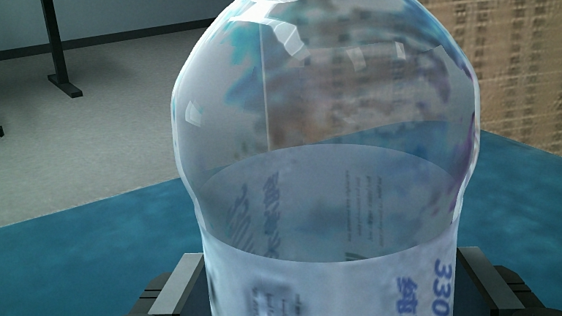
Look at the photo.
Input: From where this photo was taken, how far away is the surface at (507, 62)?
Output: 60.8 cm, roughly.
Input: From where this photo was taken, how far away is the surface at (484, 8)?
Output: 58.3 cm, roughly.
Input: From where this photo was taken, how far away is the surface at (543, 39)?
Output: 60.7 cm, roughly.
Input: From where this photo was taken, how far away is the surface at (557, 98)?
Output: 63.5 cm, roughly.
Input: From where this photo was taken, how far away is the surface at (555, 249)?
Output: 31.2 cm, roughly.
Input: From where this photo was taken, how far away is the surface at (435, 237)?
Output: 10.8 cm, roughly.
